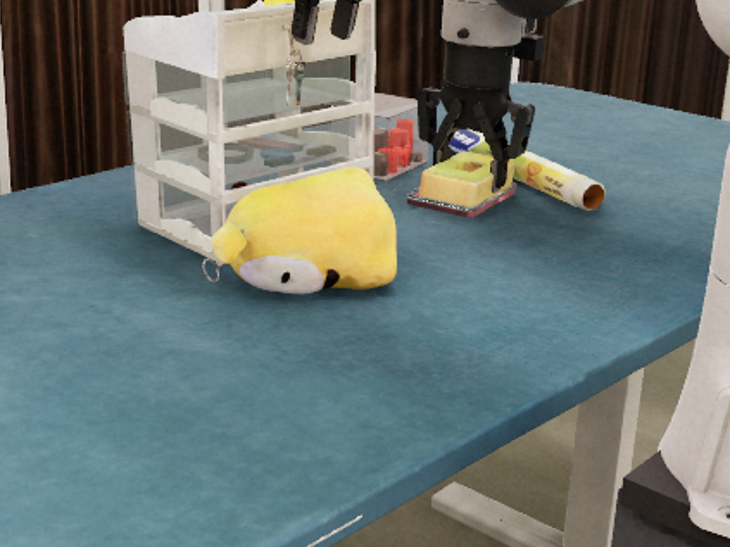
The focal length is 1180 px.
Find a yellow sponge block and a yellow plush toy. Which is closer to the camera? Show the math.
Yellow sponge block: at (447, 178), depth: about 132.0 cm
Yellow plush toy: at (294, 223), depth: about 104.4 cm
Comparison: 104.4 < 132.0
Answer: yellow plush toy
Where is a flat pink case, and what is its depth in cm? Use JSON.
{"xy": [473, 213], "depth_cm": 131.5}
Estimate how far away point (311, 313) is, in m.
1.047
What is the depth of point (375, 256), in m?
1.076
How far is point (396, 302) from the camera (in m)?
1.077
